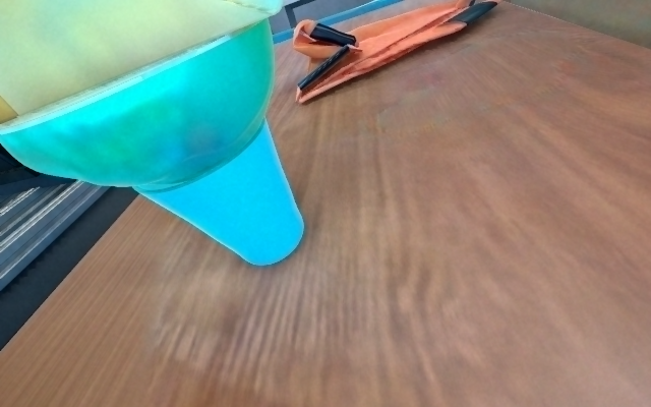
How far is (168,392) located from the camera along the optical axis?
74 millimetres

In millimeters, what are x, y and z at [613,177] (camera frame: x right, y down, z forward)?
(106, -10, 81)

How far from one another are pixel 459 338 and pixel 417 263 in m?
0.024

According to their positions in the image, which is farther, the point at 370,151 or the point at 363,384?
the point at 370,151

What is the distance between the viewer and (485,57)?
0.555ft

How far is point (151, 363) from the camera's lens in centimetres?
8.2

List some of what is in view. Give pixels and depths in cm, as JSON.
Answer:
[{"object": "orange bag", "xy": [337, 67], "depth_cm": 21.2}, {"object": "blue cup", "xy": [243, 206], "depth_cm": 6.6}]

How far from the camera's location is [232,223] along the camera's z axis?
0.069 m

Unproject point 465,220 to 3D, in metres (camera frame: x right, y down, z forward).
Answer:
(0.054, 0.007, 0.086)

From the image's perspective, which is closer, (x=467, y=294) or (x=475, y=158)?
(x=467, y=294)

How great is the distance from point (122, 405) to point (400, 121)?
18.2cm

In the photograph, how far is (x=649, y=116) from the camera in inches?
3.72

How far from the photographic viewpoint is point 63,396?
0.272ft

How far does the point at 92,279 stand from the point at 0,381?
45 mm

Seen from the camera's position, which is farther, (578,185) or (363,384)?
(578,185)

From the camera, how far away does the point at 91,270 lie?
12.8 cm

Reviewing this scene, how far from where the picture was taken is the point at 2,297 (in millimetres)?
174
